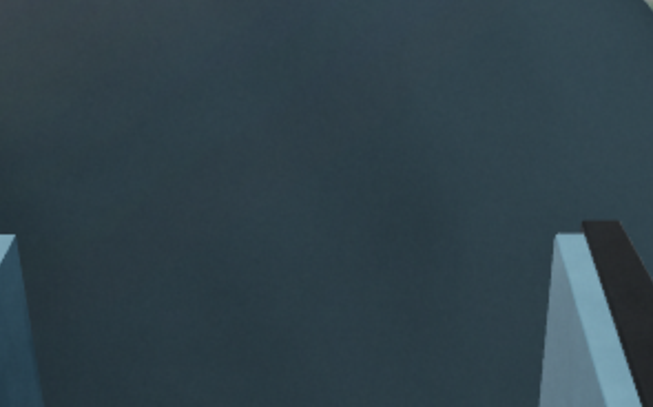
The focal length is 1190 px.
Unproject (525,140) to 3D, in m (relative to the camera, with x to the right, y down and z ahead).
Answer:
(0.034, -0.011, 0.200)

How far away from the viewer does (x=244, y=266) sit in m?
0.213

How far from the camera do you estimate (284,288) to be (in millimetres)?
213

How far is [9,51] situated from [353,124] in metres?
0.060

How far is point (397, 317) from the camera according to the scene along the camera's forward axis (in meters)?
0.212

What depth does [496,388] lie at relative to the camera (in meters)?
0.213

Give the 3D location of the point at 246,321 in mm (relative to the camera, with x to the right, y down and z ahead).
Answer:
(-14, 22, 216)

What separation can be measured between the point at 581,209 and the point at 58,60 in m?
0.093

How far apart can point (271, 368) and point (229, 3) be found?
0.066 metres

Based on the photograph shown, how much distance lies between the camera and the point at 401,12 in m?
0.197

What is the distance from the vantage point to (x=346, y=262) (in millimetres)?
211

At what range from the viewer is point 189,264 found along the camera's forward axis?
215 mm

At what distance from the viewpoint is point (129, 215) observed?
21.3 cm

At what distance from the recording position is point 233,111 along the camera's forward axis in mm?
205

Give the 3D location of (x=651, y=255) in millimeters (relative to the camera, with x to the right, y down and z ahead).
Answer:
(56, 9, 203)
